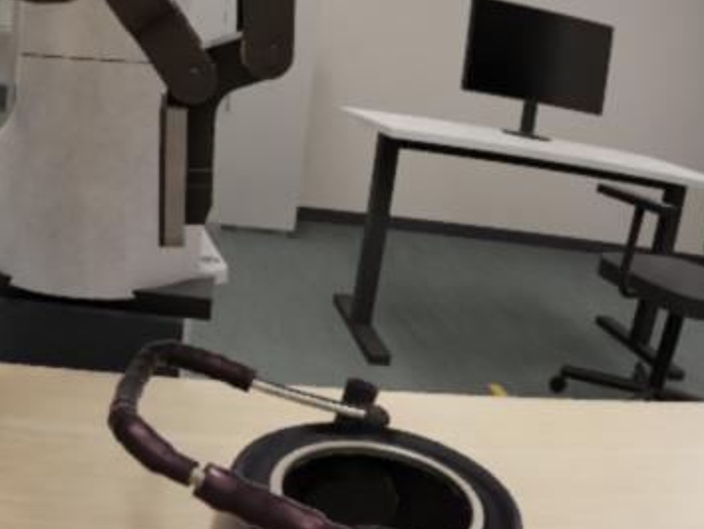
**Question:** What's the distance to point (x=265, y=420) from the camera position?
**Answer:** Around 33.3cm.

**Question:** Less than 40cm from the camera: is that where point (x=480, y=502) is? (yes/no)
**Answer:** Yes.

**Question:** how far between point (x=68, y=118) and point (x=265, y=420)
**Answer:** Around 21.2cm.

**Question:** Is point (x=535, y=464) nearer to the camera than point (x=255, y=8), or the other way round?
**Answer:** Point (x=255, y=8).

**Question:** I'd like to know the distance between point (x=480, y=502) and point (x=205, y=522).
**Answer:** Around 10.2cm.

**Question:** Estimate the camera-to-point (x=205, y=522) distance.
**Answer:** Around 25.0cm.

